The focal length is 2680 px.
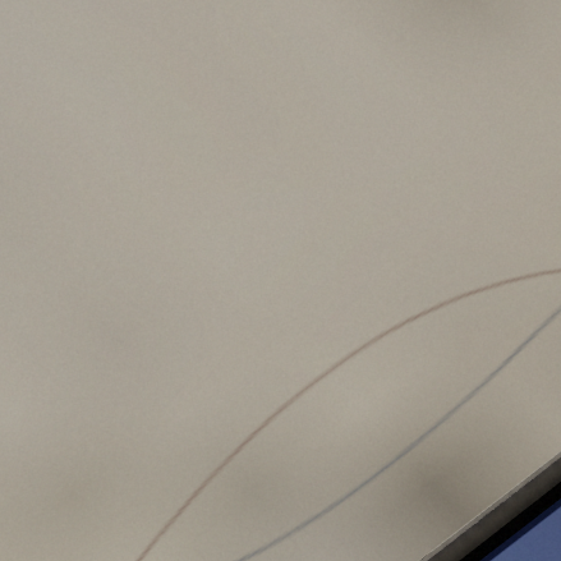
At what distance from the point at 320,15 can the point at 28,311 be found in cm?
6.2

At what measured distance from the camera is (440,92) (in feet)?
1.237

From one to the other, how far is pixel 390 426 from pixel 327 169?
39 mm

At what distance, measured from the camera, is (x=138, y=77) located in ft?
1.228

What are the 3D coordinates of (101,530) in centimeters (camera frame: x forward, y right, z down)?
(34.4, -2.3, 3.2)

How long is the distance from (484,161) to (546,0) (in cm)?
2.9

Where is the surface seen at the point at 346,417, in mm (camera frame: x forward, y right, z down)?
(354, 9, 18)

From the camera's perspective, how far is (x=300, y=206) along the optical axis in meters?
0.367

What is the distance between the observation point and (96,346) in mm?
355

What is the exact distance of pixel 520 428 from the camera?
0.355 meters

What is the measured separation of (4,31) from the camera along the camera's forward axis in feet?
1.233

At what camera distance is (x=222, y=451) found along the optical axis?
0.350 m

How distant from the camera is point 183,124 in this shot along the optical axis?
0.371 m

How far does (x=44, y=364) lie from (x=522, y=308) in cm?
6.5

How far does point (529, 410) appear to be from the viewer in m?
0.356

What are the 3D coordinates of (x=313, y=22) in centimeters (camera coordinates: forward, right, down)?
(38.0, 0.5, -3.7)
